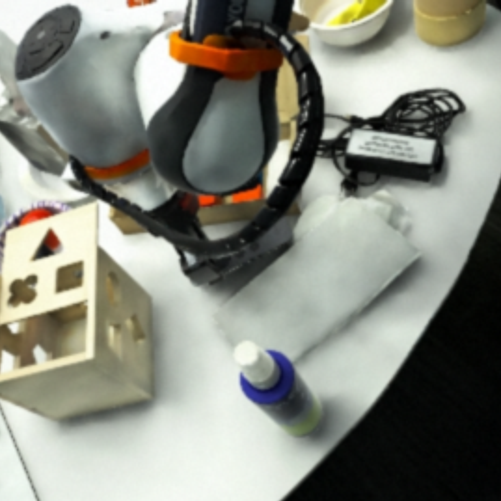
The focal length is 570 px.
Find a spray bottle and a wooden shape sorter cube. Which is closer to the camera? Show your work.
Spray bottle: at (295, 401), depth: about 52.1 cm
Wooden shape sorter cube: at (103, 369), depth: about 59.7 cm
Compare the depths: 52.1 < 59.7
Closer to the camera: spray bottle
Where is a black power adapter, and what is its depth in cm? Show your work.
Location: (412, 159)
Endpoints: (335, 144), (442, 162)
Apparent size = sqrt((442 - 335)^2 + (162 - 144)^2) = 109 px
Actual size: about 13.3 cm
Depth = focal length * actual size / apparent size = 570 * 13.3 / 109 = 69.6 cm
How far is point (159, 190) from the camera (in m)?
0.537
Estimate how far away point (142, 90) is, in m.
0.437
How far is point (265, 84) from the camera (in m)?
0.384
